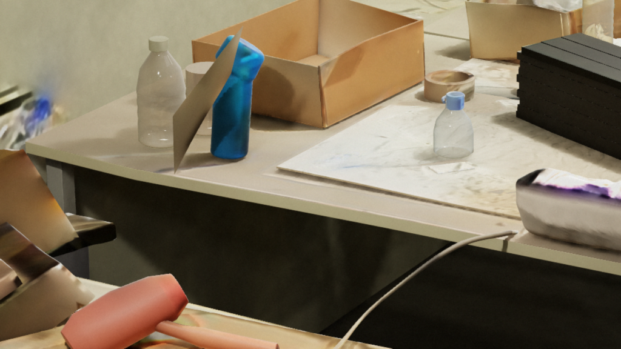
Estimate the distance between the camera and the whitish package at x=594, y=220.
roughly 4.01 m
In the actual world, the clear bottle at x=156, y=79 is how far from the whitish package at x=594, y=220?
roughly 0.98 m
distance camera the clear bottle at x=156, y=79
roughly 4.56 m
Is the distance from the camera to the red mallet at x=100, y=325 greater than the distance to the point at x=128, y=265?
no
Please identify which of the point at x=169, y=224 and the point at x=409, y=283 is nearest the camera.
the point at x=169, y=224
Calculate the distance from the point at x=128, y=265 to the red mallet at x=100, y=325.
roughly 1.35 m
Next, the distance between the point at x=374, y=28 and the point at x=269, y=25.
roughly 0.22 m
